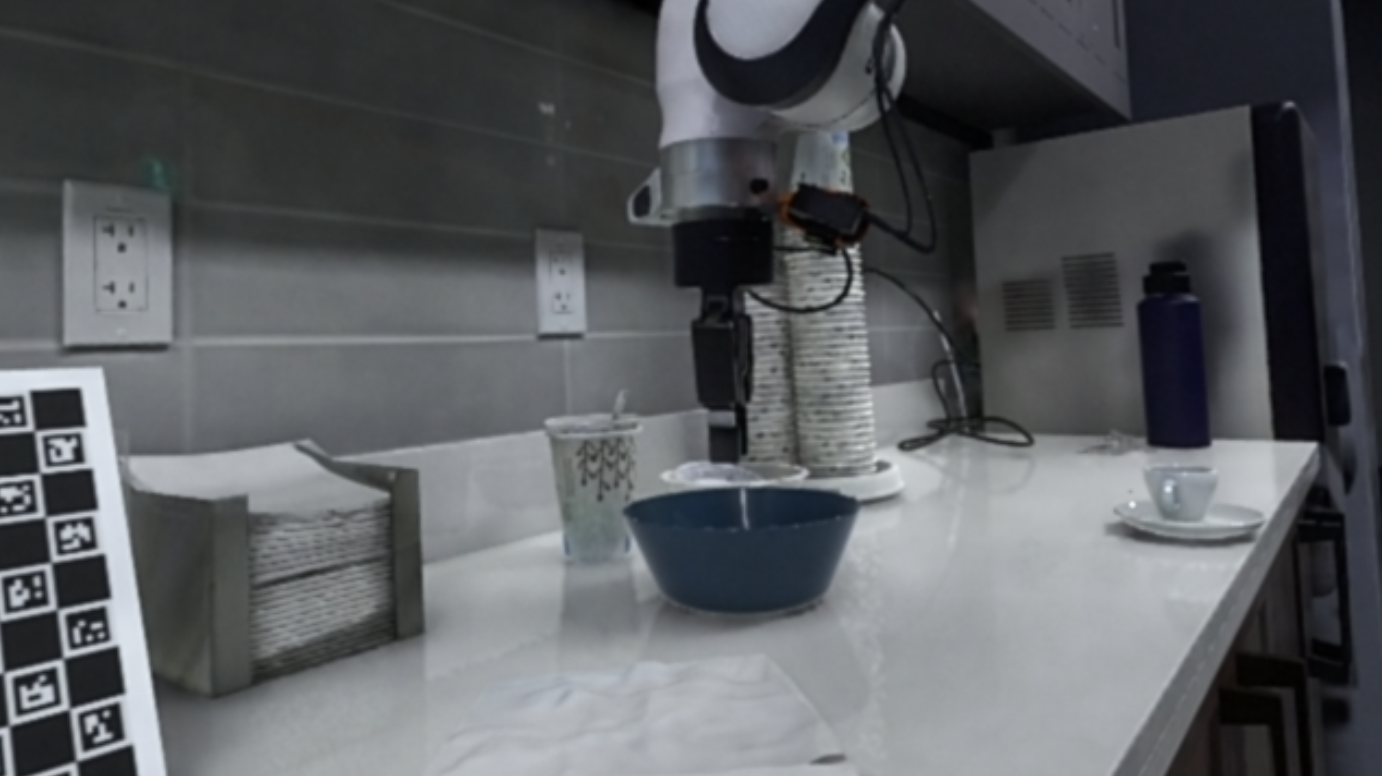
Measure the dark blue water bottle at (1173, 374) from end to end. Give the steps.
Physical span ~ 23.9 cm
Edges: (1167, 292), (1179, 448)
Span in the image = sqrt((1179 - 1167)**2 + (448 - 292)**2) = 156 px
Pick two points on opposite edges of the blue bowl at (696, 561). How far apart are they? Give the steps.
Physical span ~ 14.4 cm
Edges: (639, 550), (845, 550)
Span in the image = 845 - 639 = 206 px
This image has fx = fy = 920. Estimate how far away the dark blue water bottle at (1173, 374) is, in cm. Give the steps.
Distance = focal length * physical span / span in the image = 920 * 23.9 / 156 = 140.9 cm
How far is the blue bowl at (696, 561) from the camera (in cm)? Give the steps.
Distance = focal length * physical span / span in the image = 920 * 14.4 / 206 = 64.3 cm
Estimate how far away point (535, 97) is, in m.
1.00
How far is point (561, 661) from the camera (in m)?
0.55
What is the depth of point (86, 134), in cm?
65.0
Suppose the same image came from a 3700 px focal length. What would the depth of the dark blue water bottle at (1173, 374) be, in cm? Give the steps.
Distance = focal length * physical span / span in the image = 3700 * 23.9 / 156 = 566.9 cm
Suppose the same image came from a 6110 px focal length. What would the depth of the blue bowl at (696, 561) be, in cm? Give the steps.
Distance = focal length * physical span / span in the image = 6110 * 14.4 / 206 = 427.1 cm
